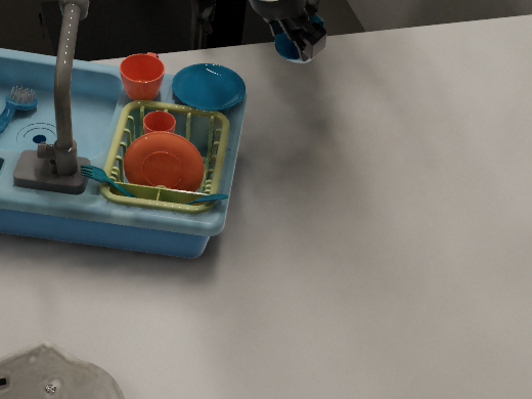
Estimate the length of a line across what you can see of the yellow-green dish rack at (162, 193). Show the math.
Real span ≈ 14.2 cm
Opposite edges: (110, 148), (222, 166)
Span in the image = √((222 - 110)² + (166 - 148)²) = 113 px
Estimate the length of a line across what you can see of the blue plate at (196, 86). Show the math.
Real span ≈ 10.0 cm
Opposite edges: (172, 87), (245, 87)
Span in the image = 245 - 172 = 73 px
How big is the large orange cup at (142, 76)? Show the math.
Real span ≈ 6.4 cm
Opposite edges: (142, 54), (142, 100)
Span in the image = 100 - 54 = 46 px
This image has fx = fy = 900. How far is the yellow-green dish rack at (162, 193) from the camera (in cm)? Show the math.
Depth = focal length × real span / span in the image = 900 × 14.2 / 113 = 113.1 cm
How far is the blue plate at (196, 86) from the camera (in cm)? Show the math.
Depth = focal length × real span / span in the image = 900 × 10.0 / 73 = 123.3 cm
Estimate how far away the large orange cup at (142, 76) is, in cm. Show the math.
Depth = focal length × real span / span in the image = 900 × 6.4 / 46 = 125.2 cm
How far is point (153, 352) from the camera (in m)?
1.06
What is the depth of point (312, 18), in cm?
124.3
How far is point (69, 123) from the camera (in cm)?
102.5
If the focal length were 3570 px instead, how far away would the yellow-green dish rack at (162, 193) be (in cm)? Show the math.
Depth = focal length × real span / span in the image = 3570 × 14.2 / 113 = 448.6 cm
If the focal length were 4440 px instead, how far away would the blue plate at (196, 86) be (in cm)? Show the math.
Depth = focal length × real span / span in the image = 4440 × 10.0 / 73 = 608.2 cm
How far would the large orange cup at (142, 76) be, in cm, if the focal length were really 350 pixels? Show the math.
Depth = focal length × real span / span in the image = 350 × 6.4 / 46 = 48.7 cm
